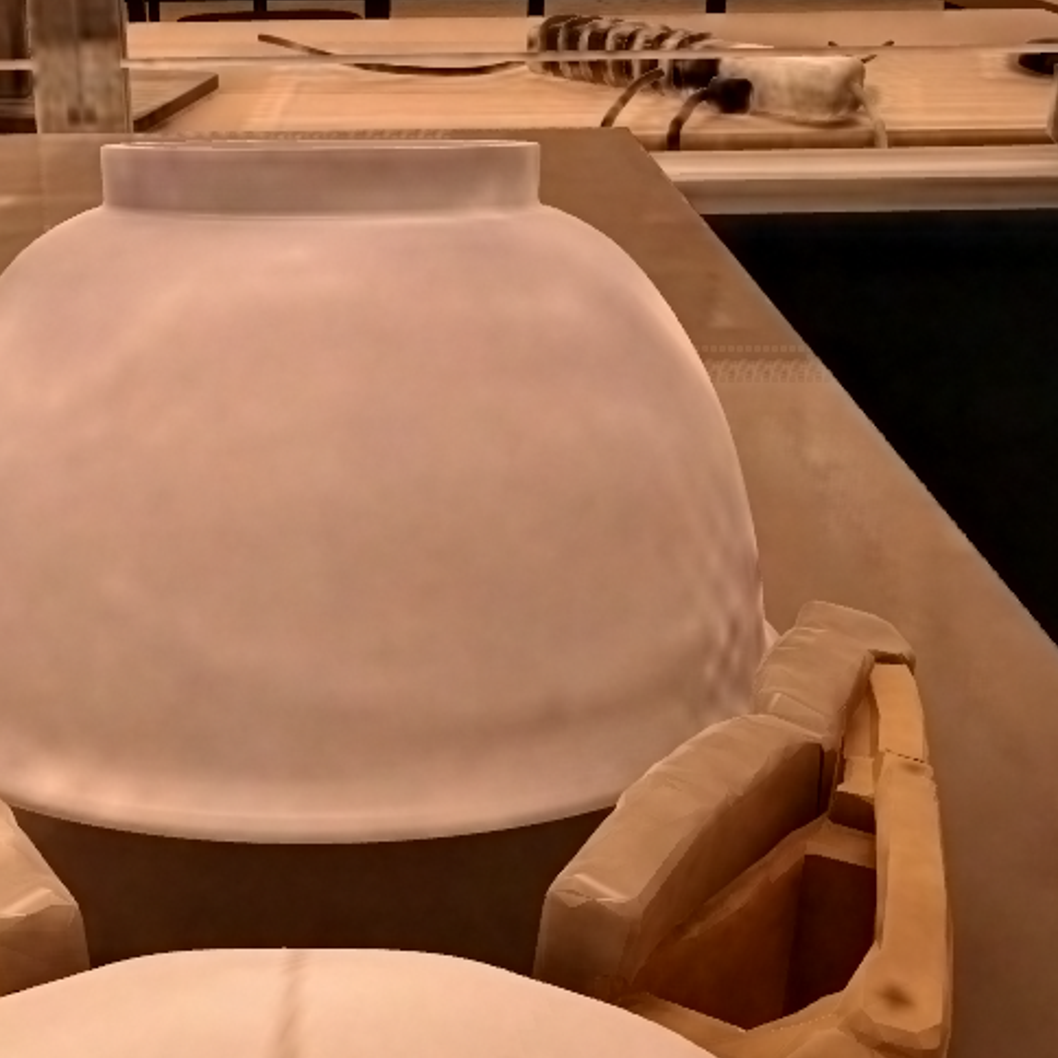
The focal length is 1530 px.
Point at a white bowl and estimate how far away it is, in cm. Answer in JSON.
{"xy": [361, 525], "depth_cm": 15.9}
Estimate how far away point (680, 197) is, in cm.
59.5
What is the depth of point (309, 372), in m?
0.163
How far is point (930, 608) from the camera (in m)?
0.293
